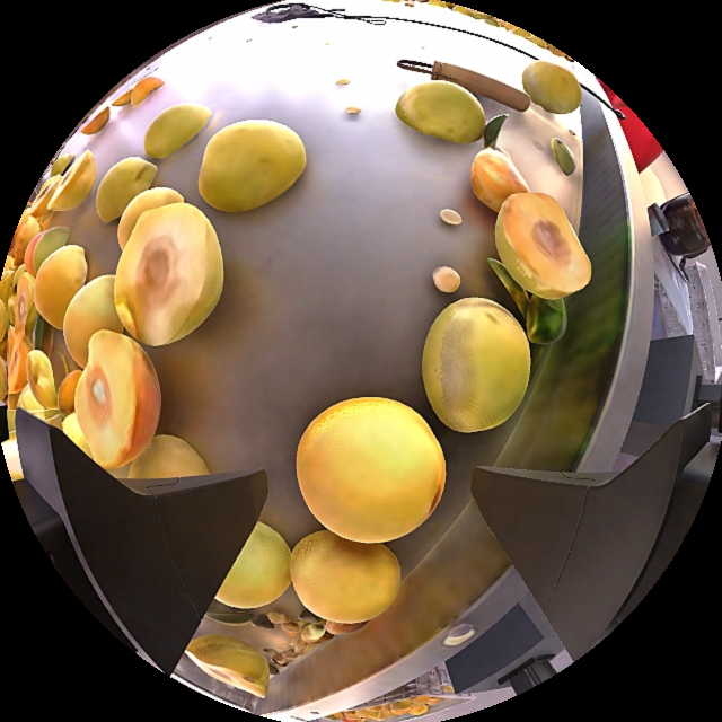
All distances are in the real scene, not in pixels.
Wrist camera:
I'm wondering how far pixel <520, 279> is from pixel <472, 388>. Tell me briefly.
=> Estimated: 5.4 cm.
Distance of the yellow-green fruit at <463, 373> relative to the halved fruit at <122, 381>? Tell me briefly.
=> Somewhere around 13.4 cm.
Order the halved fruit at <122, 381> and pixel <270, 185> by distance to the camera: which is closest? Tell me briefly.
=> Going with the halved fruit at <122, 381>.
